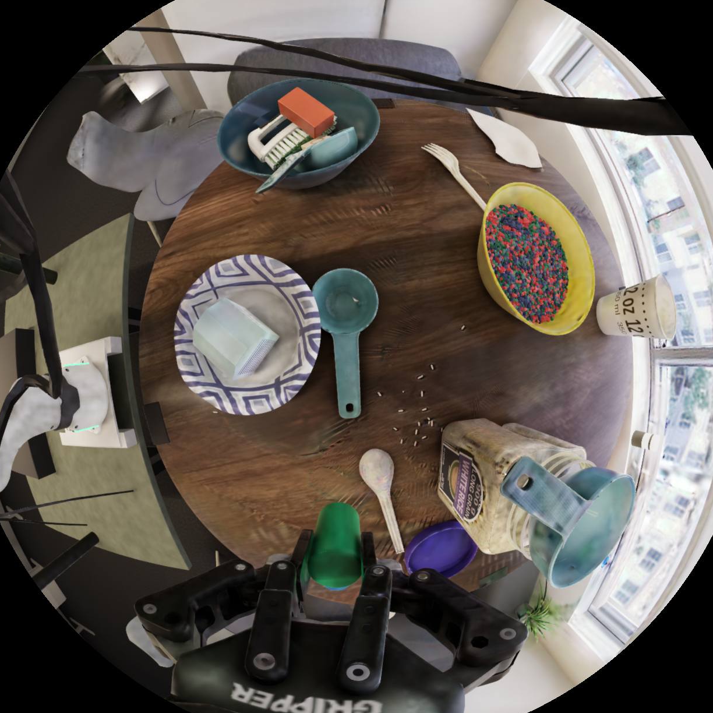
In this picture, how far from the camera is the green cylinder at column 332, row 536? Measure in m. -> 0.125 metres.
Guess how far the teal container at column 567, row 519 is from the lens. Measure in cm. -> 10.0 centimetres.
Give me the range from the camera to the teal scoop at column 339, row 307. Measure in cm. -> 27.4 centimetres.
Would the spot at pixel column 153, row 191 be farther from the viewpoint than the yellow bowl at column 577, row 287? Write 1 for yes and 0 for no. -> 1
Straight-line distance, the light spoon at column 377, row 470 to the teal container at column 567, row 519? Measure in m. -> 0.196 metres.
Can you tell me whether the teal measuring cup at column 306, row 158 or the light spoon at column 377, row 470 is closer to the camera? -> The teal measuring cup.
